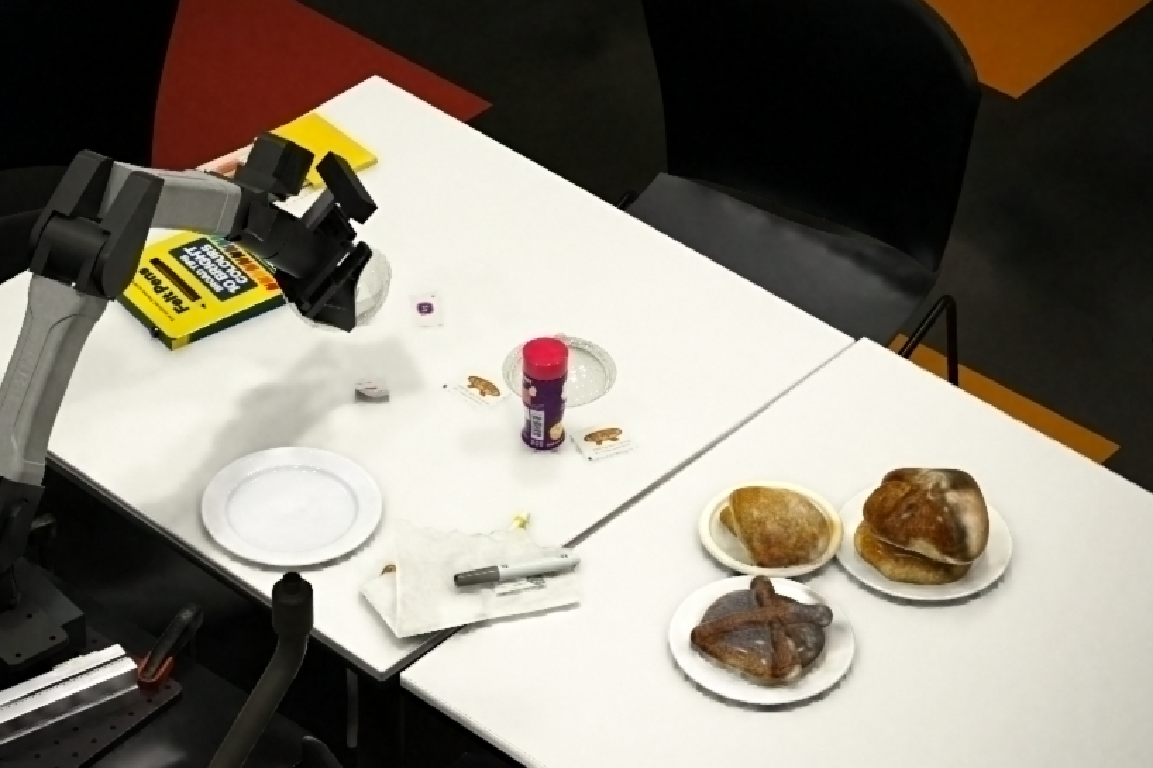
What would you say the width of the large brown bread near <922, 519> is?
a: 3 centimetres
b: 2 centimetres
c: 7 centimetres
d: 13 centimetres
Answer: d
Work out how far the dark brown bread near <760, 640> is from the golden bread roll near <782, 515>.
a: 16 centimetres
b: 9 centimetres
Answer: a
Any idea how wide the dark brown bread near <760, 640> is?
a: 18 centimetres
b: 9 centimetres
c: 12 centimetres
Answer: c
Grasp planning: width of the golden bread roll near <782, 515>?
a: 7 centimetres
b: 13 centimetres
c: 9 centimetres
Answer: c
